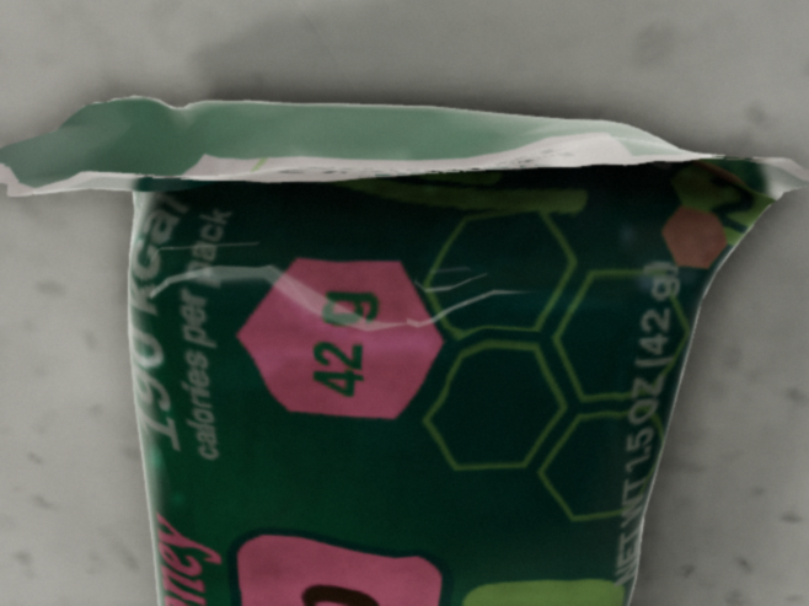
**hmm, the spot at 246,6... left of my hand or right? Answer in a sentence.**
With the gripper as reference, the spot at 246,6 sits to the left.

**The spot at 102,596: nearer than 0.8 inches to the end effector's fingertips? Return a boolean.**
false

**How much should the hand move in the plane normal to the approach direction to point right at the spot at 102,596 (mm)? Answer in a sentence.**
To center the spot at 102,596 on the tool axis, the gripper moves 34 millimeters to the left and 31 millimeters down.

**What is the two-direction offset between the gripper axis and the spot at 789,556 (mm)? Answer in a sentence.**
To line the gripper up with the spot at 789,556 in its own frame, it should move 40 millimeters to the right and 23 millimeters down.

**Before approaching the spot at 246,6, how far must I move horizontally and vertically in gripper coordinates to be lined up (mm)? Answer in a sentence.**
To center the spot at 246,6 on the tool axis, the gripper moves 11 millimeters to the left and 36 millimeters up.

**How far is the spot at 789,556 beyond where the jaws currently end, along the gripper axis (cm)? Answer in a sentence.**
In the gripper's forward direction, the gap from the tips to the spot at 789,556 measures 0.9 centimeters.

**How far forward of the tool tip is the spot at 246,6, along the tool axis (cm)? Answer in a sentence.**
Along the gripper's pointing direction, the spot at 246,6 lies ahead of the fingertips by 1.0 centimeters.

